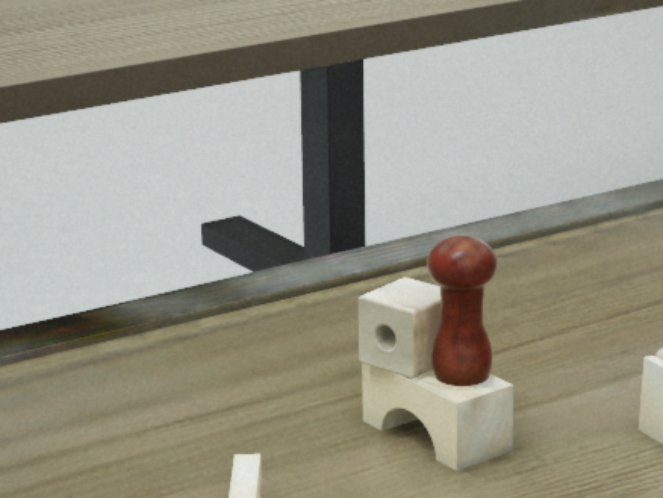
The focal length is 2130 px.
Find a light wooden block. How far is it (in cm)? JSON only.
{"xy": [479, 410], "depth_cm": 84.0}
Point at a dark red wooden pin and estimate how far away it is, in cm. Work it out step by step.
Position in the image: (456, 262)
Edges: (461, 236), (461, 385)
Size in pixels = 385 - 236 = 149 px
Physical size ≈ 6.0 cm
Distance from the camera = focal length · physical size / size in pixels = 2130 · 6.0 / 149 = 85.8 cm
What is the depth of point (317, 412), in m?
0.896
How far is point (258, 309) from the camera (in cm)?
101.2
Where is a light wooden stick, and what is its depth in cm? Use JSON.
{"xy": [245, 476], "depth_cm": 79.0}
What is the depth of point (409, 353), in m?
0.851
